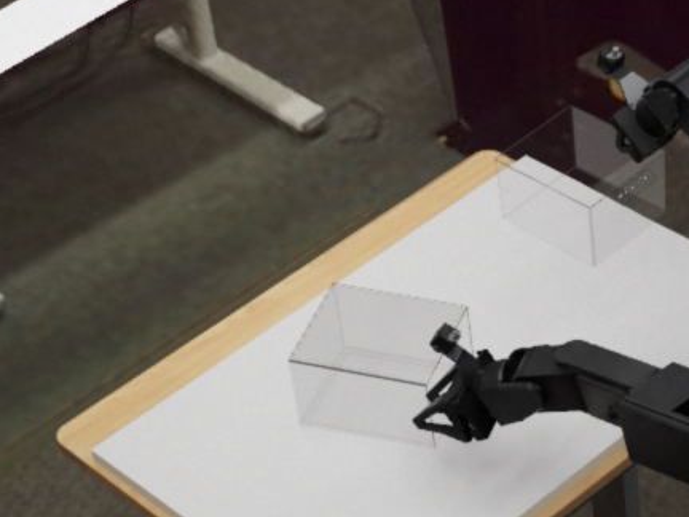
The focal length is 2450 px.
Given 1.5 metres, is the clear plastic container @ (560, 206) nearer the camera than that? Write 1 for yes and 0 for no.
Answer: 0
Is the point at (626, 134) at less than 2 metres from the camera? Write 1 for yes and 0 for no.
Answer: 0
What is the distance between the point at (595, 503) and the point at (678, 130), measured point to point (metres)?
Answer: 0.86 metres.
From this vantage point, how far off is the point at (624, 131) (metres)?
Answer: 3.04 metres.
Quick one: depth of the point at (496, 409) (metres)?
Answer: 2.92 metres.
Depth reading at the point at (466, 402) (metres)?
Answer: 2.93 metres.
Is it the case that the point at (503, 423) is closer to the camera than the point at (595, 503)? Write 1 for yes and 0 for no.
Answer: 1
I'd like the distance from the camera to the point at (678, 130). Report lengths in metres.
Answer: 3.02 metres.
